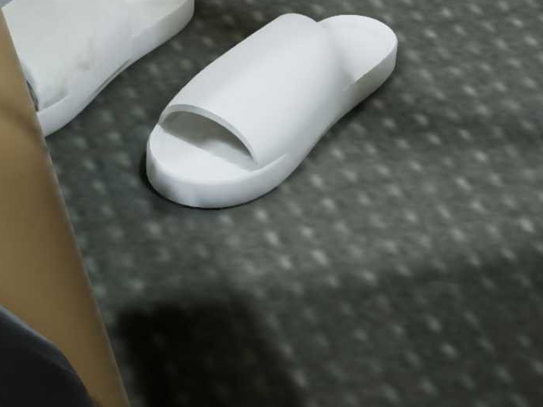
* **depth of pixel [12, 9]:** 139 centimeters
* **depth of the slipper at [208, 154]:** 133 centimeters
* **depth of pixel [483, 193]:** 135 centimeters
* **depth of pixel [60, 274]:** 55 centimeters
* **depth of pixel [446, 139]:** 140 centimeters
